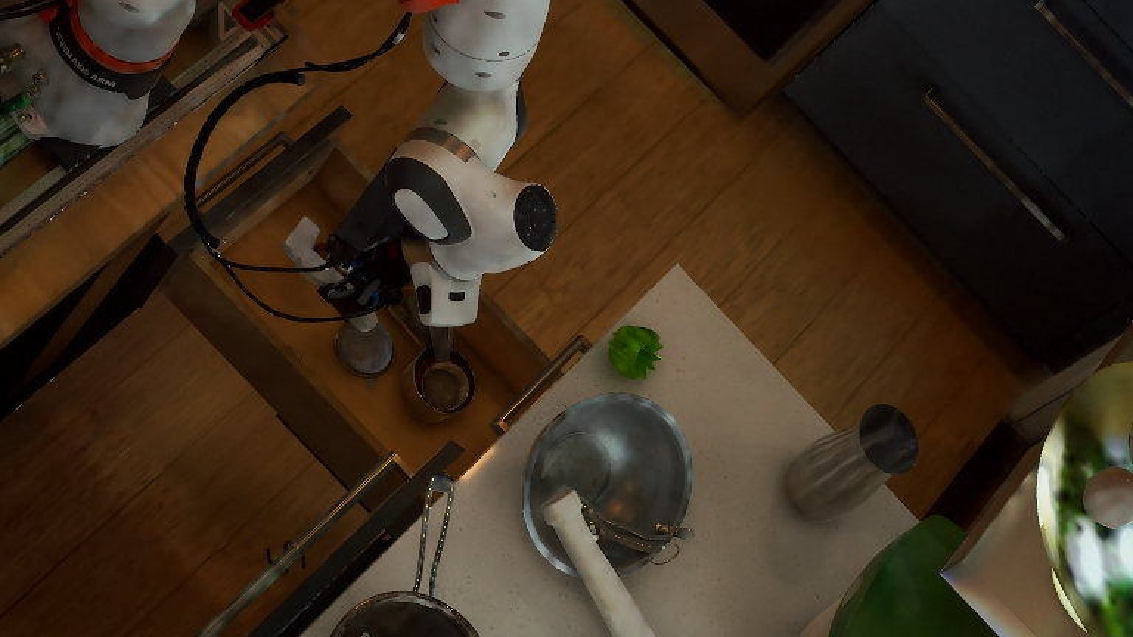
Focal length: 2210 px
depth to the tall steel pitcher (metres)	2.4
